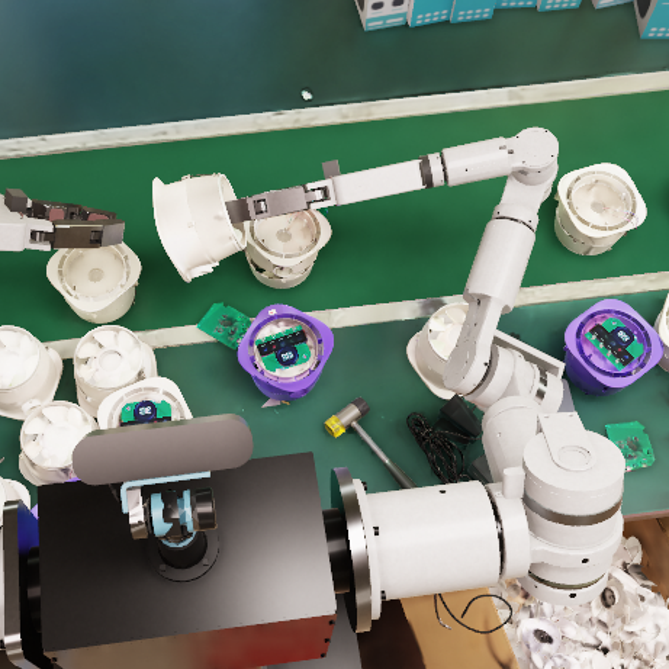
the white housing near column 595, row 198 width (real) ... 0.16 metres.
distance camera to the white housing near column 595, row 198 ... 1.84 metres.
